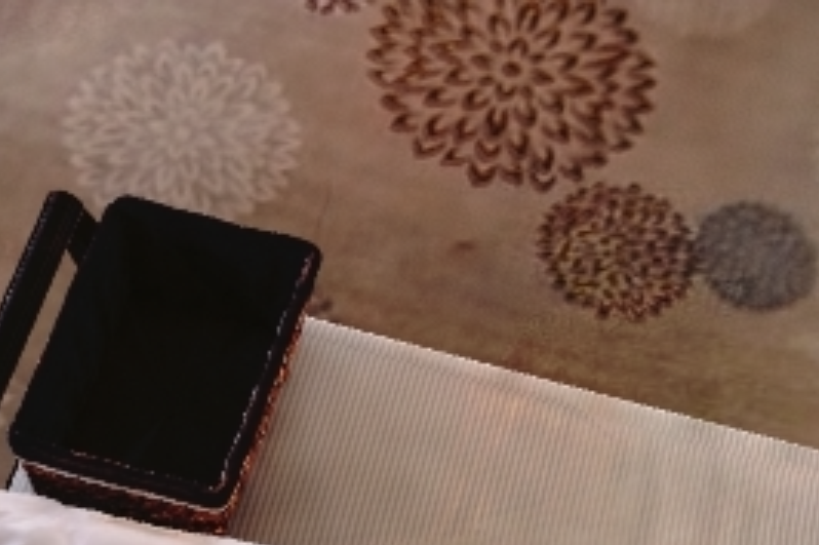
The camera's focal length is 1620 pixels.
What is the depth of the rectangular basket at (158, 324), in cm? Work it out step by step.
Physical size ≈ 31.6 cm
Edge pixels: (56, 322), (273, 406)
Size in the image = sqrt((273 - 56)^2 + (406 - 322)^2) = 233 px
Distance = focal length * physical size / size in the image = 1620 * 31.6 / 233 = 219.7 cm
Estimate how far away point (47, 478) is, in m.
2.19
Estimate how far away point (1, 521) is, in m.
2.06
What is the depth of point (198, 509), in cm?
213.0
